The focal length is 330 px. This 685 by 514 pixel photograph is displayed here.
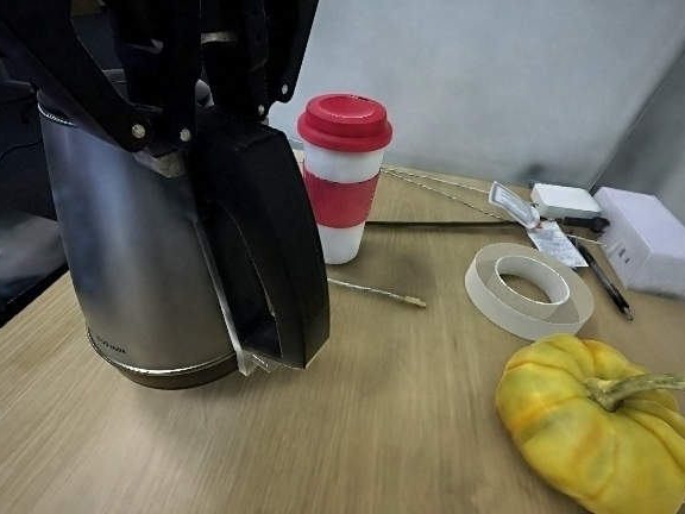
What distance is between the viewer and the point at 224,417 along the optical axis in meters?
0.267

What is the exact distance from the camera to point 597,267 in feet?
1.504

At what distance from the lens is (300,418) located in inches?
10.77

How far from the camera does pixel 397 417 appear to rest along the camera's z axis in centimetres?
28.4

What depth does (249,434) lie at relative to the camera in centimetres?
25.9

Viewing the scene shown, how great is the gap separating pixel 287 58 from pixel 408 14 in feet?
1.565

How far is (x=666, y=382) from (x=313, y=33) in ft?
2.034

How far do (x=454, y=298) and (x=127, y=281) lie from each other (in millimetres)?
334

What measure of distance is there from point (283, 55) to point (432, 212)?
1.361ft

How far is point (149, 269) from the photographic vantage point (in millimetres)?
174

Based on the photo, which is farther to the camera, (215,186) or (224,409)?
(224,409)

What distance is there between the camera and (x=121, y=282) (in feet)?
0.578

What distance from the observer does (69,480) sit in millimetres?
223

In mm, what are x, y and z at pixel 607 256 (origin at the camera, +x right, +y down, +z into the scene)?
(377, -1, 492)

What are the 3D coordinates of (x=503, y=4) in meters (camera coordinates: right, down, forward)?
(0.234, -0.368, 0.496)

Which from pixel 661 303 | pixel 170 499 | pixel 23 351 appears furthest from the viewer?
pixel 661 303

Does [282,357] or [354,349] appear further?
[354,349]
